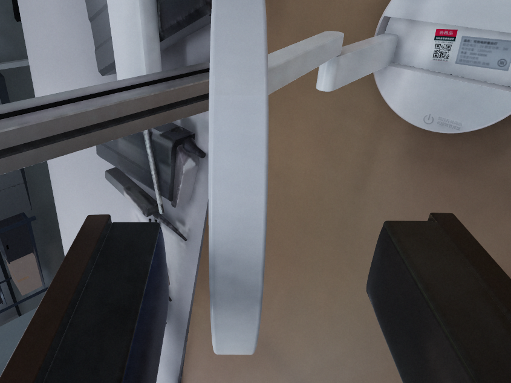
- Give the horizontal offset in the image from the fingertips to the white foldable desk lamp @ (453, 72). [metres] Digits only. Count right as positive.
= +0.157
- fingertips—the spot at pixel (386, 9) distance? [metres] Digits only.
= 0.275
- Estimate how far the spot at pixel (390, 136) sits to the left or right of the gripper tips. [metres] Digits only. Positive means right.
= +0.144
- How far in the gripper's pointing direction does the white foldable desk lamp @ (453, 72) lie beyond the fingertips? [metres] Digits only.
= 0.219
- Given the gripper's current pointing direction, how far ahead of the fingertips is the spot at pixel (390, 136)? [metres] Digits only.
= 0.268
